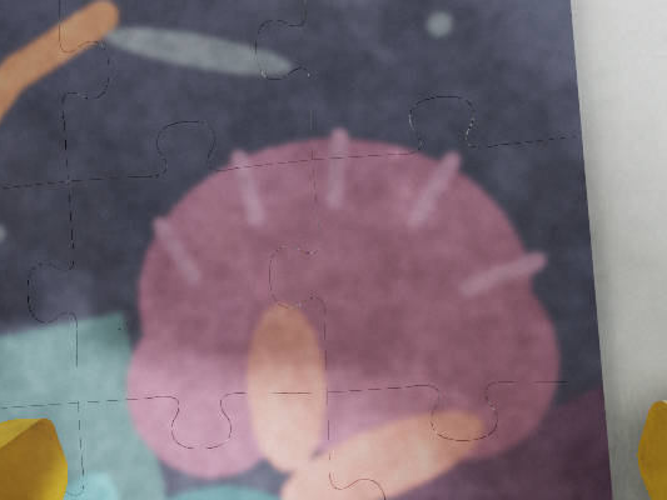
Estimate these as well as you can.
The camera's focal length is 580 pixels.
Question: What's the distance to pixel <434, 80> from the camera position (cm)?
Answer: 11.3

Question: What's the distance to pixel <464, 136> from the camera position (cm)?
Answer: 11.2

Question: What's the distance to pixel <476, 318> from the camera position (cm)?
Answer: 11.1

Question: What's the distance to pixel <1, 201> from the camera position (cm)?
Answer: 12.4

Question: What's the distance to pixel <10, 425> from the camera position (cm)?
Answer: 8.7

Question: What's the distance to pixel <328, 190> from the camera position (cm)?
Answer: 11.5

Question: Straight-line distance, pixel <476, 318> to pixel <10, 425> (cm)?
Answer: 8.0

